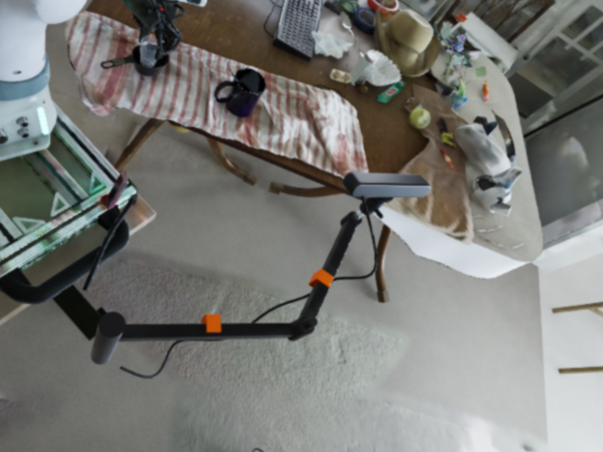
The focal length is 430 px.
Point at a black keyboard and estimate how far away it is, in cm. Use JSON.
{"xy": [300, 0], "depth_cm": 147.3}
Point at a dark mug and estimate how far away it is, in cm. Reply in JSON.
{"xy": [250, 83], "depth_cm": 113.0}
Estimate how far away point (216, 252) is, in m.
1.834
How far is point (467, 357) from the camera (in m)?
2.080
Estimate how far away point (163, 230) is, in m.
1.787
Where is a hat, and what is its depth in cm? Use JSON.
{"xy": [399, 45], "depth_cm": 150.0}
